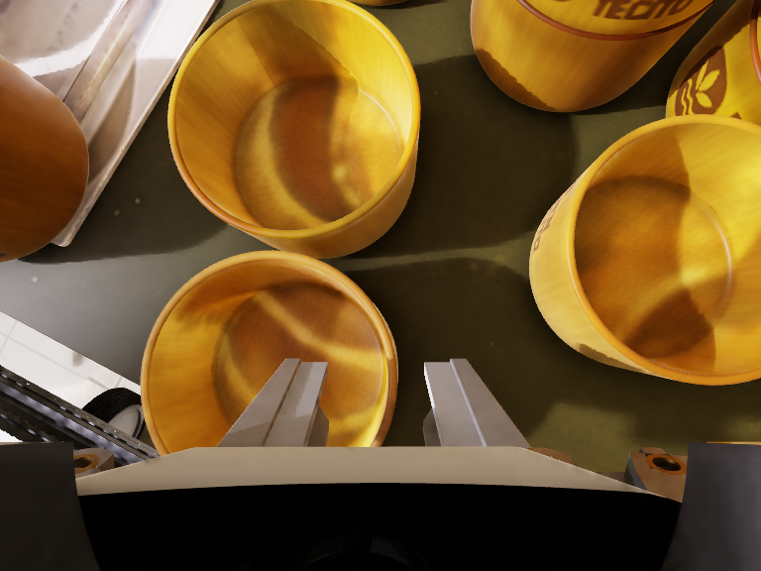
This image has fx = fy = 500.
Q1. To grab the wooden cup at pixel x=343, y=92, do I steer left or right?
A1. left

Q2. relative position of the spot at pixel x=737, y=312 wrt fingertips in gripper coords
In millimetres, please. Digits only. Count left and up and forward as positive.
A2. -134, 13, 46

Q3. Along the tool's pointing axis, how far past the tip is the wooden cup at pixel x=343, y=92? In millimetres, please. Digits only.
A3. 91

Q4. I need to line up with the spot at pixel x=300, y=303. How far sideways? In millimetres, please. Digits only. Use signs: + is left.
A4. 32

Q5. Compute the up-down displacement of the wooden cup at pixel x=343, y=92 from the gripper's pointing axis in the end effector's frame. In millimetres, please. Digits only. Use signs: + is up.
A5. 99

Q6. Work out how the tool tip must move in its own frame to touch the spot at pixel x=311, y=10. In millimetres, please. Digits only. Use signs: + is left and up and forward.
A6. 23, 119, 54

